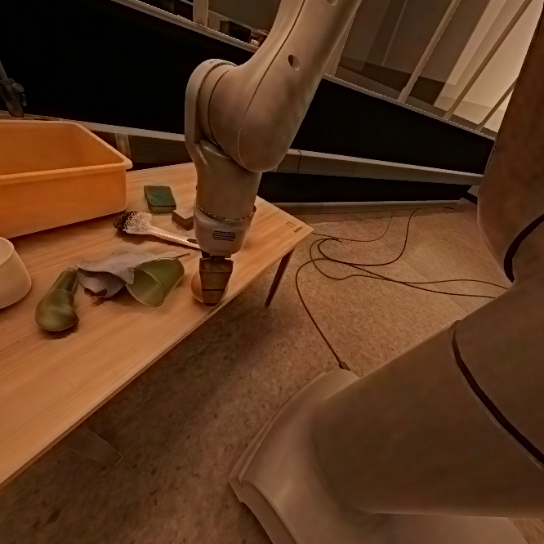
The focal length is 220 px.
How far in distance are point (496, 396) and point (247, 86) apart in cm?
32.9

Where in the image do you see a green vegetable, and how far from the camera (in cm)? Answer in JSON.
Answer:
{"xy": [47, 314], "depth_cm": 29.4}

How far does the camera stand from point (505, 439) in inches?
7.19

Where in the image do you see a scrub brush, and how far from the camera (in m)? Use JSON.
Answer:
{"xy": [140, 224], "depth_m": 0.470}

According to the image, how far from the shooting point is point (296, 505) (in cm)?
39.9

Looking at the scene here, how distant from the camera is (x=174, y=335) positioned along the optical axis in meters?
0.366

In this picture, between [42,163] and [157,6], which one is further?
[157,6]

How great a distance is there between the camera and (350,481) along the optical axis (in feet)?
1.135

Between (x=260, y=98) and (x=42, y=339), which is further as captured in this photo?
(x=42, y=339)

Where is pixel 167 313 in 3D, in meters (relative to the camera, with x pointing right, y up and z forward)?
(-0.195, -0.073, 0.389)

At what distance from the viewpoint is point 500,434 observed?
0.605 feet

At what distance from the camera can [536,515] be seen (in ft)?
0.674

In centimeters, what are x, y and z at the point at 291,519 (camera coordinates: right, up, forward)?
(3.0, -42.0, 38.5)

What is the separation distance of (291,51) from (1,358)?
49.7cm

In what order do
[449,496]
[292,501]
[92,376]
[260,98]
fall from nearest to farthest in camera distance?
[260,98] < [449,496] < [92,376] < [292,501]

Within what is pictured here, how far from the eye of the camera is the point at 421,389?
0.244 meters

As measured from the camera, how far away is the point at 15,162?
49.1cm

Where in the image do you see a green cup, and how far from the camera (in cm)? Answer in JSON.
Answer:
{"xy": [143, 289], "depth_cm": 39.8}

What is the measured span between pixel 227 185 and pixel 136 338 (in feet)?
0.941

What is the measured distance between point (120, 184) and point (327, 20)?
515mm
